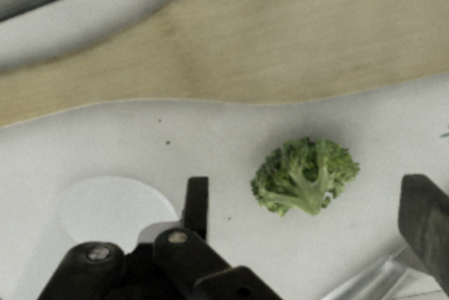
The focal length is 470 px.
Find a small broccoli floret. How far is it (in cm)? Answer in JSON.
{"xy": [322, 169], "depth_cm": 17.7}
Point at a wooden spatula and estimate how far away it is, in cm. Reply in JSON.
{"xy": [251, 43], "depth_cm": 16.3}
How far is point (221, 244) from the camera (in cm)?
23.4
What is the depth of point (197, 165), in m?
0.204
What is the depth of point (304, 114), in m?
0.188
